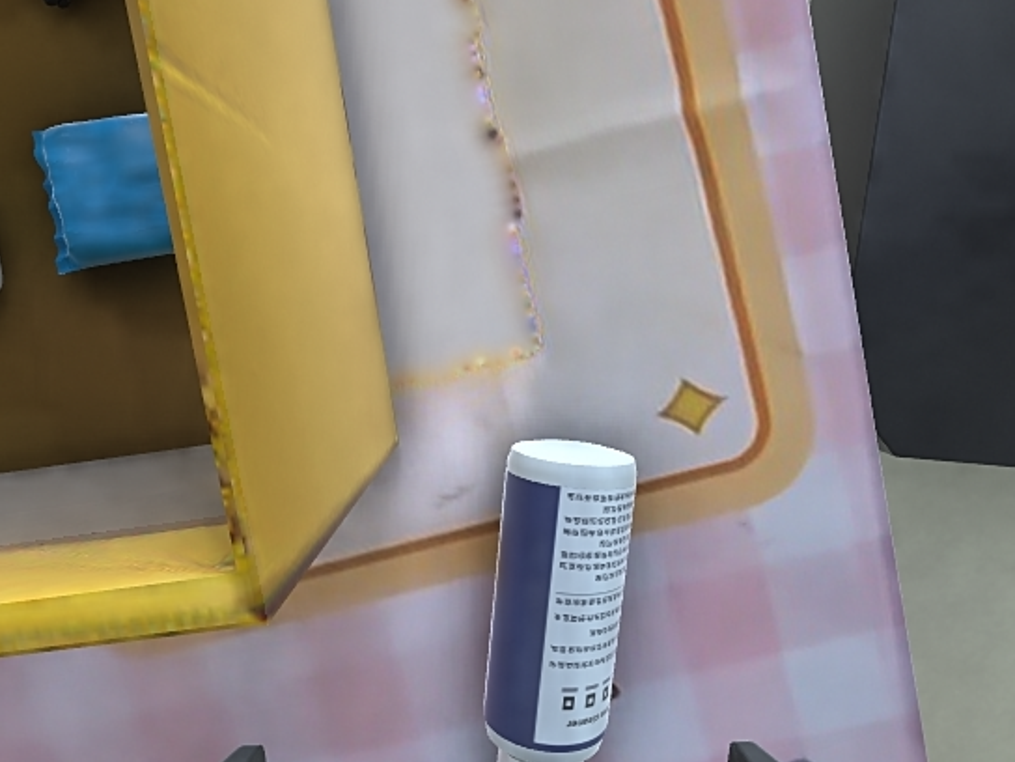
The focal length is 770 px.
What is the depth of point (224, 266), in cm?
9.3
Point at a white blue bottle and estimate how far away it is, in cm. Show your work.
Position in the image: (534, 591)
Endpoints: (490, 624), (617, 638)
Apparent span = sqrt((617 - 490)**2 + (638 - 624)**2) = 128 px
True span ~ 3.1 cm
Depth = focal length * true span / apparent span = 770 * 3.1 / 128 = 18.6 cm
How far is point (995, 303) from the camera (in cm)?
66.2
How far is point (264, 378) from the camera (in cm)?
10.2
